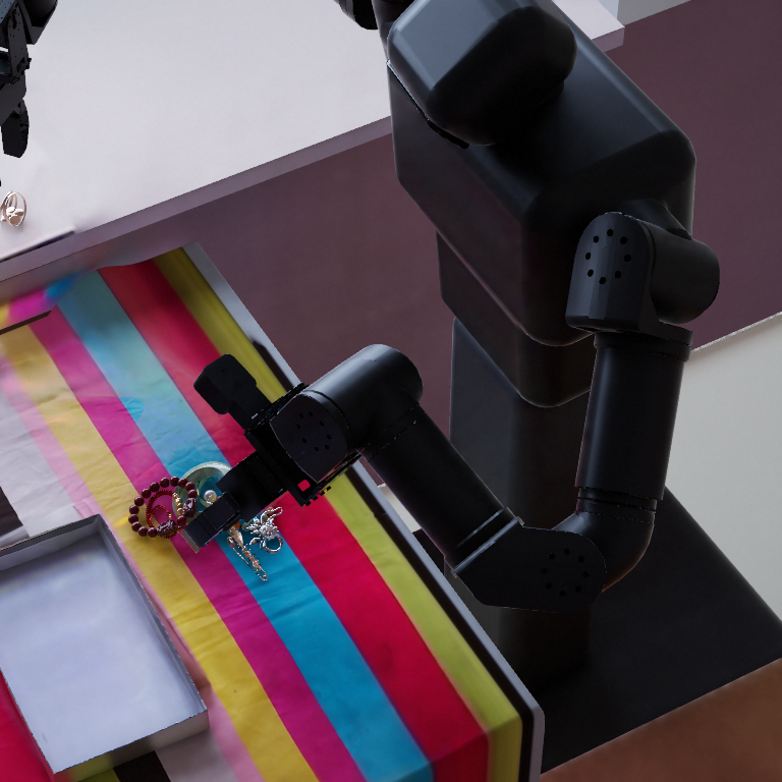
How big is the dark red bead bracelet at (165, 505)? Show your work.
Real size ≈ 8.7 cm
Edges: (132, 530), (194, 484)
Size in the image = √((194 - 132)² + (530 - 484)²) = 77 px
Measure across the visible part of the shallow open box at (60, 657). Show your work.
Real size ≈ 18.0 cm
Edges: (5, 683), (156, 612)
Size in the image = √((156 - 5)² + (683 - 612)²) = 167 px
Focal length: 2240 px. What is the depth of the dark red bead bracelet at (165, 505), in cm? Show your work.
Distance from the camera = focal length · real size / size in the image = 2240 · 8.7 / 77 = 253.1 cm
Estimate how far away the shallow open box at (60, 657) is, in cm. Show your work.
Distance from the camera = focal length · real size / size in the image = 2240 · 18.0 / 167 = 241.4 cm
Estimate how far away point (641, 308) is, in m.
2.088
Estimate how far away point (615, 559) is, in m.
2.124
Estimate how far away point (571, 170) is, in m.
2.173
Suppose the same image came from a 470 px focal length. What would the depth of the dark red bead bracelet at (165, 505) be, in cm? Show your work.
Distance from the camera = focal length · real size / size in the image = 470 · 8.7 / 77 = 53.1 cm
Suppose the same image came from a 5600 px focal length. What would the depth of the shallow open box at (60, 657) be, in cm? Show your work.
Distance from the camera = focal length · real size / size in the image = 5600 · 18.0 / 167 = 603.6 cm
